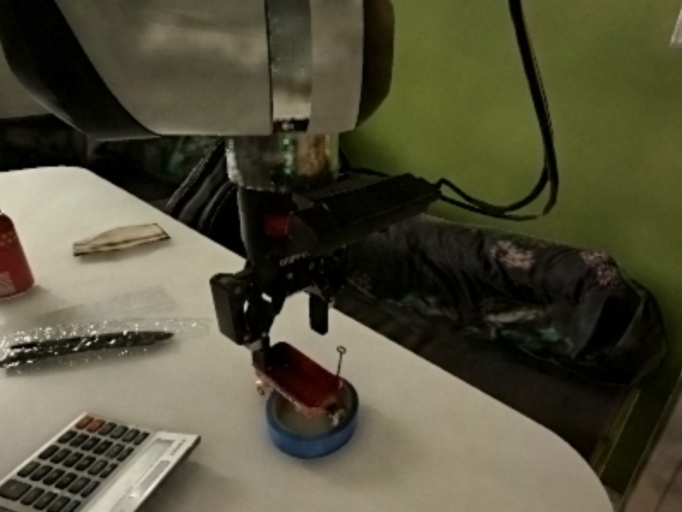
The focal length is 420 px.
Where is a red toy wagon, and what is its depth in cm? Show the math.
Position in the image: (296, 380)
Edges: (256, 381), (341, 386)
Size in the image = √((341 - 256)² + (386 - 381)²) = 85 px
True size ≈ 9.3 cm
Depth = focal length × true size / size in the image = 420 × 9.3 / 85 = 46.0 cm
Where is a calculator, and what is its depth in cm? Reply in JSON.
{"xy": [98, 451], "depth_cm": 38.4}
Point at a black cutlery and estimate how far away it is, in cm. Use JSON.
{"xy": [74, 347], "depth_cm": 50.7}
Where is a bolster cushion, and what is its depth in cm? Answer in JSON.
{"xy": [461, 272], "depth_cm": 91.2}
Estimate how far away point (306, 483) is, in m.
0.385
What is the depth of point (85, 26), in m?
0.167
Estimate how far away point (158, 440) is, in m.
0.395
